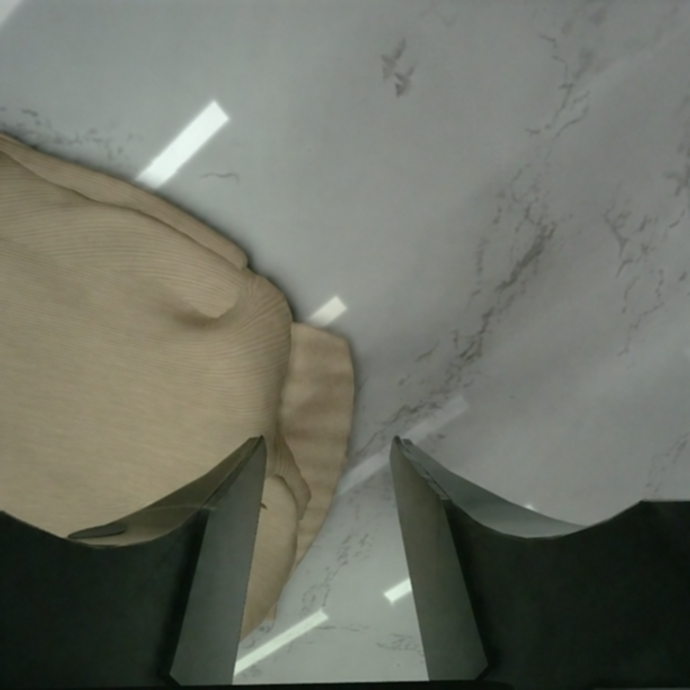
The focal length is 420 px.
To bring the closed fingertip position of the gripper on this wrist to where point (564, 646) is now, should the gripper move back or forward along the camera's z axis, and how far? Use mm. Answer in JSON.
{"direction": "back", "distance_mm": 95}

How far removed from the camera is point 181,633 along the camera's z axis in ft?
0.223

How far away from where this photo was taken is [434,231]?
0.138 metres

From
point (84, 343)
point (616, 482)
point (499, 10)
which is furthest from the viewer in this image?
point (616, 482)

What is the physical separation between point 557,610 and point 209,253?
0.410ft

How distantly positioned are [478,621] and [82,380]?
0.143 meters

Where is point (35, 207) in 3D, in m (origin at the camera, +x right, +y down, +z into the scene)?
(-0.095, -0.042, 0.128)

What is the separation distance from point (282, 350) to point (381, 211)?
57mm

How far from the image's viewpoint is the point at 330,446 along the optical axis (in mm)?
160

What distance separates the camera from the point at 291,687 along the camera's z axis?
0.97 inches

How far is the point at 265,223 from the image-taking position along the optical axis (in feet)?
0.447

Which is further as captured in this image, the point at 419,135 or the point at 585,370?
the point at 585,370

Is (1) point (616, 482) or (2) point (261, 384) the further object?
(1) point (616, 482)

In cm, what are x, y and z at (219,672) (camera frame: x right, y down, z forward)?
(-2.8, 7.3, 9.2)

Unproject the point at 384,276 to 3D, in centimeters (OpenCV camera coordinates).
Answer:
(1.4, -2.3, 14.2)

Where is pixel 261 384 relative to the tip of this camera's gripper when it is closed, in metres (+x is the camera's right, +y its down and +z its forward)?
(-0.024, -0.016, 0.004)

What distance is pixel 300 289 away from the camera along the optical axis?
0.144m

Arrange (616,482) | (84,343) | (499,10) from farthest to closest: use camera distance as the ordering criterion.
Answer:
1. (616,482)
2. (84,343)
3. (499,10)

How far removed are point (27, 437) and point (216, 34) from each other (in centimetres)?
15.2

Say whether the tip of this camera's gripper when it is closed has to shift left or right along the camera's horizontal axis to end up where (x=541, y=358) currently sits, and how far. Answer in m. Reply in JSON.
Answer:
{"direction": "right", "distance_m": 0.077}

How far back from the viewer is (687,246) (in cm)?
14.1

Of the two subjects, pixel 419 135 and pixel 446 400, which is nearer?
pixel 419 135

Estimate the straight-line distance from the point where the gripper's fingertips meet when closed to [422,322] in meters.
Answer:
0.051

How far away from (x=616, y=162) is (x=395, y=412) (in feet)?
0.363

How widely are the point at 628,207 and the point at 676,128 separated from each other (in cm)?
2.5

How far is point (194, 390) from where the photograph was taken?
147mm

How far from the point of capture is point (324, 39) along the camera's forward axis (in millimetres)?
120
